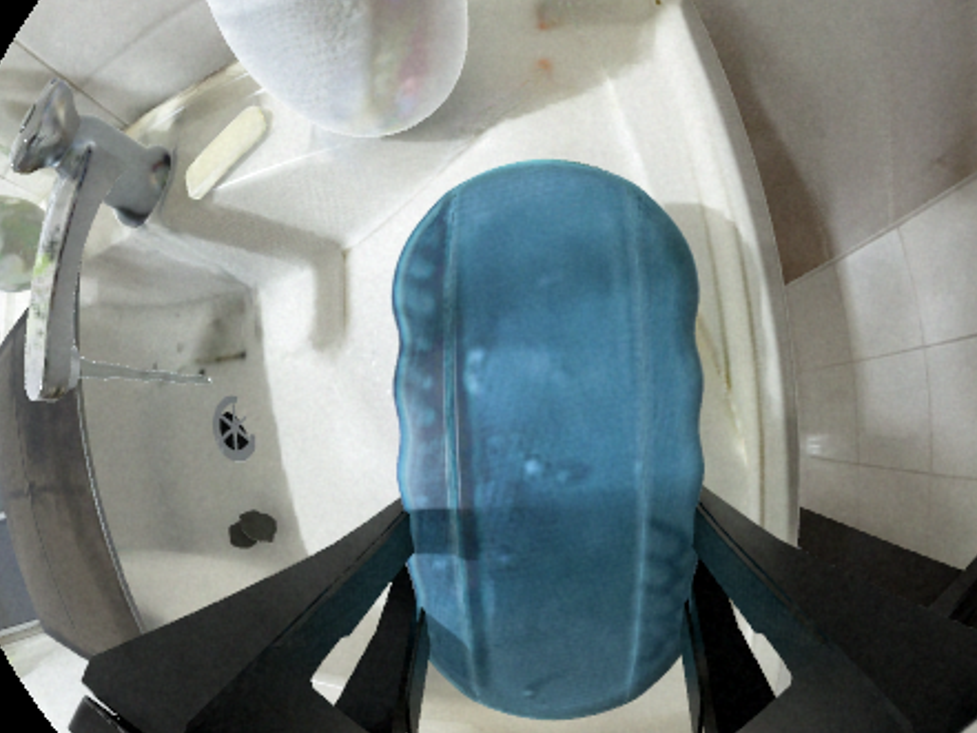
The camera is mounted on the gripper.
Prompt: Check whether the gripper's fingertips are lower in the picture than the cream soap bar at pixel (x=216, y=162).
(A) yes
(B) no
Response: (A)

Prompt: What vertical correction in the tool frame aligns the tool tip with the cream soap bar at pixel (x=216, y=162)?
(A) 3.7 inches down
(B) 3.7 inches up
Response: (B)

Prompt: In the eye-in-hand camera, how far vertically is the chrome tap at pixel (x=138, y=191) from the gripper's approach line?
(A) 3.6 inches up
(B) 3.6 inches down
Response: (A)

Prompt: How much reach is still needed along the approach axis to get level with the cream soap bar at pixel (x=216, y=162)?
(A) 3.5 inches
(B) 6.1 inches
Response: (A)

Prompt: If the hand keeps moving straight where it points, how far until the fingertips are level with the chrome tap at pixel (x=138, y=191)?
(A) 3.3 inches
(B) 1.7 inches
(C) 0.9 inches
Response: (A)

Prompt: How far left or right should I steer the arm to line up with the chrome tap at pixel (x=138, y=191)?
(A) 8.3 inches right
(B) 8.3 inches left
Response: (B)

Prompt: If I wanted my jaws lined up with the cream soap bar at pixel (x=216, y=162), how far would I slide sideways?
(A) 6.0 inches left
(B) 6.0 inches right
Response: (A)

